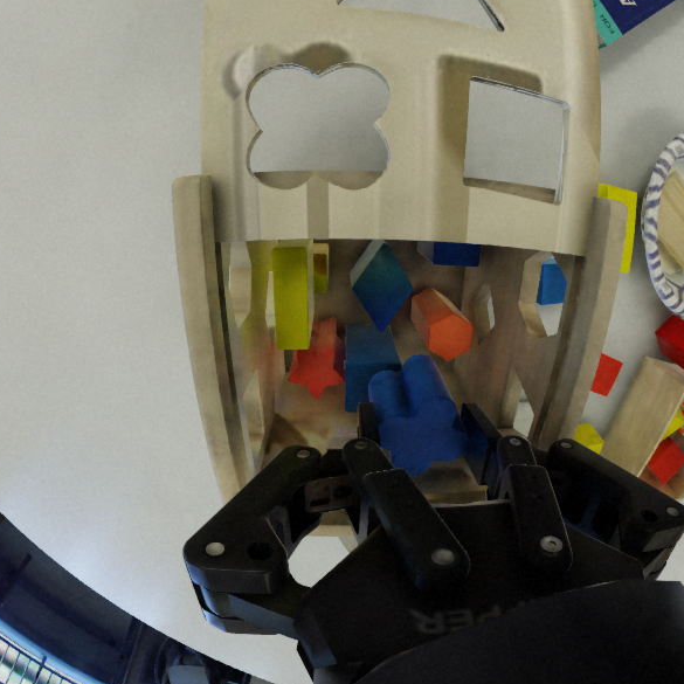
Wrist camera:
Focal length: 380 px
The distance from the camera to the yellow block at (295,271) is 14.7 cm.
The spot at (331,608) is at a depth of 5.9 cm.
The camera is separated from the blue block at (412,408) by 15.0 cm.
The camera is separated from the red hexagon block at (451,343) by 19.6 cm.
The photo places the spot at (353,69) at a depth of 19.1 cm.
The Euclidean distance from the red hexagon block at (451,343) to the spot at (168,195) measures 20.1 cm.
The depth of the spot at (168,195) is 22.0 cm.
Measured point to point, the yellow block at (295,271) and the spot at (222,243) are 3.8 cm apart.
